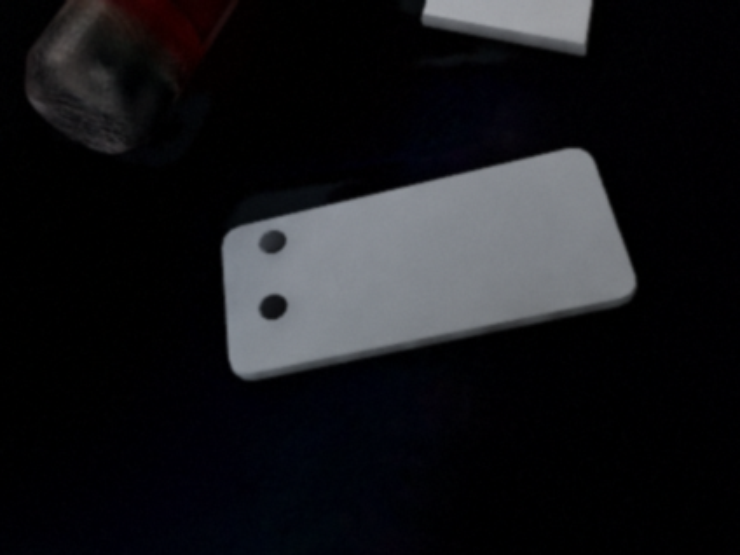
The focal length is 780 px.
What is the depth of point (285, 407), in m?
0.304
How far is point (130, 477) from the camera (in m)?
0.296
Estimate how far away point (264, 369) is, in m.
0.303
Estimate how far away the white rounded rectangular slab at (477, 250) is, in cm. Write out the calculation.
Actual span ≈ 16.3 cm
Endpoints: (225, 303), (615, 222)
Apparent span = √((615 - 225)² + (303 - 222)²) = 398 px
Distance from the camera = focal length × actual span / apparent span = 780 × 16.3 / 398 = 31.9 cm
